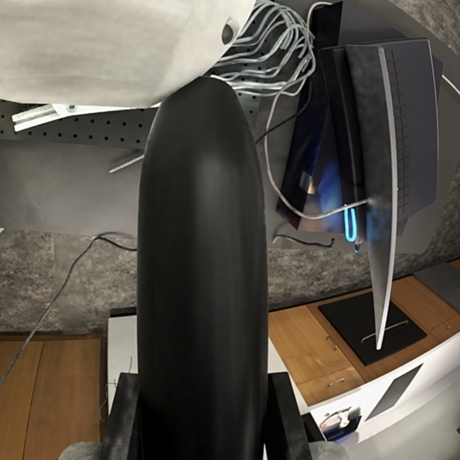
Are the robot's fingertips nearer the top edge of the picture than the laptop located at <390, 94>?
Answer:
No
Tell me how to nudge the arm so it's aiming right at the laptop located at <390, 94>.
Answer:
Right: 13.9 centimetres; up: 10.7 centimetres
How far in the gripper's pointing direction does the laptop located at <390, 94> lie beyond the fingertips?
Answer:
13.4 centimetres
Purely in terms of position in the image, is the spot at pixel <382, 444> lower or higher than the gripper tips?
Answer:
Lower
